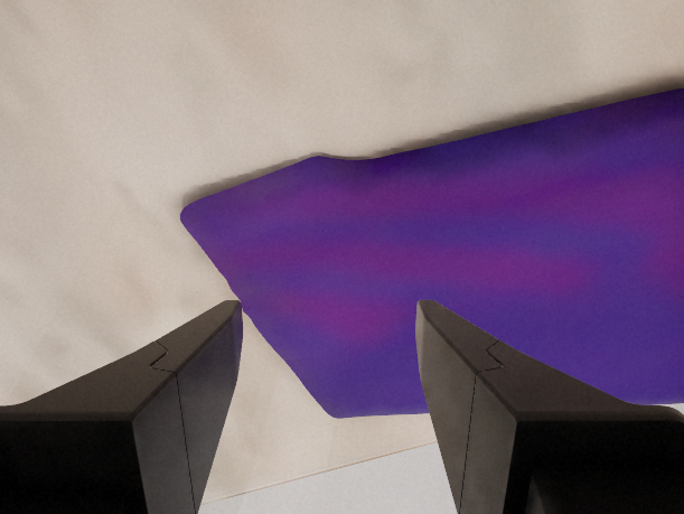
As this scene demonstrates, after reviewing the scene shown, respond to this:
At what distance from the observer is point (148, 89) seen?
332 millimetres

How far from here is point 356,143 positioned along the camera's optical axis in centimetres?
33.3

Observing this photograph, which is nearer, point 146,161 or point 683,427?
point 683,427

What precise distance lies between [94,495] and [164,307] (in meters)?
0.34

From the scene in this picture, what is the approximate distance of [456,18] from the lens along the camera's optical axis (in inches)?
11.09

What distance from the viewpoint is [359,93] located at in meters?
0.31

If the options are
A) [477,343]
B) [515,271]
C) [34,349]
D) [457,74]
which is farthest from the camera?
[34,349]

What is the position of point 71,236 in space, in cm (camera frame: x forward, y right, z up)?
(41.7, -14.7, 1.1)

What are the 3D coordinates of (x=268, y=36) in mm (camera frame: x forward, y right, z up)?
(302, -29, 87)

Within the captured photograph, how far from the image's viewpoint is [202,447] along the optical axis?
154mm

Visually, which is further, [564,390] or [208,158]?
[208,158]

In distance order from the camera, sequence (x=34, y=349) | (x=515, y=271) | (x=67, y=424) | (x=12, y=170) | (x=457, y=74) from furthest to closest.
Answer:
(x=34, y=349) > (x=12, y=170) > (x=515, y=271) > (x=457, y=74) > (x=67, y=424)

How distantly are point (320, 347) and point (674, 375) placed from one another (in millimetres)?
181

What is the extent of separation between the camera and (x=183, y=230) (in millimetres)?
396

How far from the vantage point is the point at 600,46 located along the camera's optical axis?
0.28 meters

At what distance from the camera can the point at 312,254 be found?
373mm

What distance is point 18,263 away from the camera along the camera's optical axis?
0.44 metres

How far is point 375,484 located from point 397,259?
4.127 feet

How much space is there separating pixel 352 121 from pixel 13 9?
0.15 metres

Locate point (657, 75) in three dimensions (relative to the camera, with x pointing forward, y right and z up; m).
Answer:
(0.284, 0.117, 0.067)

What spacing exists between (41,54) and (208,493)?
0.41m

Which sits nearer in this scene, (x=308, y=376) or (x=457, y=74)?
(x=457, y=74)
